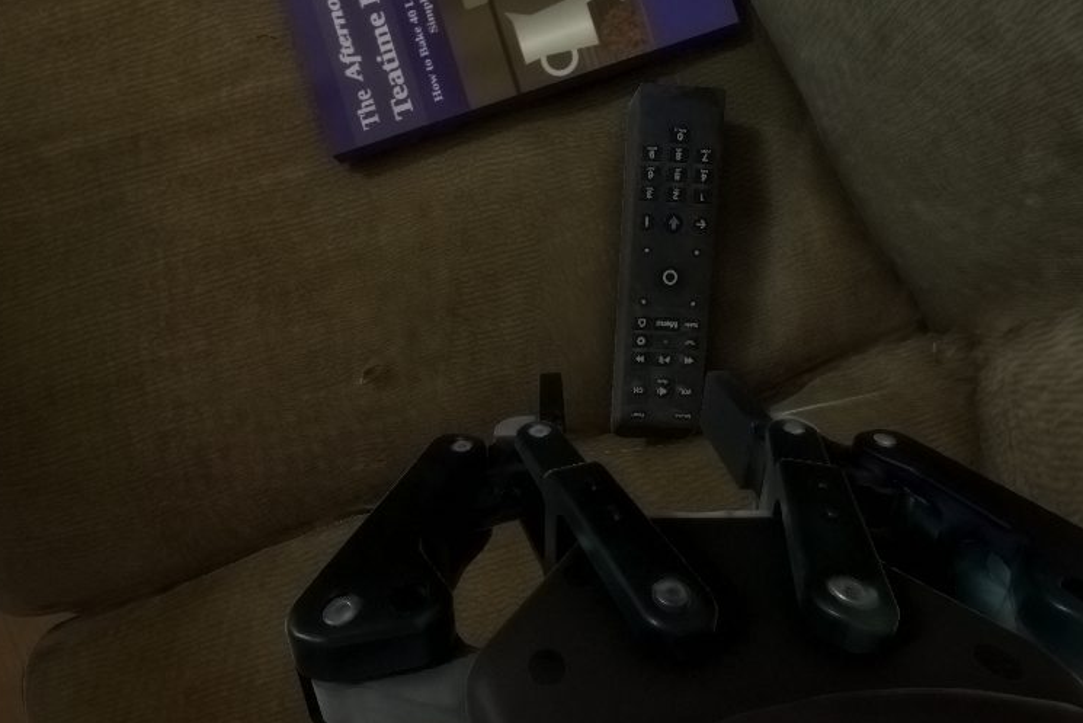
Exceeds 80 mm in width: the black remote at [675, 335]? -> no
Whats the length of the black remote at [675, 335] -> 178 mm
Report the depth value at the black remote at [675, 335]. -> 254 mm
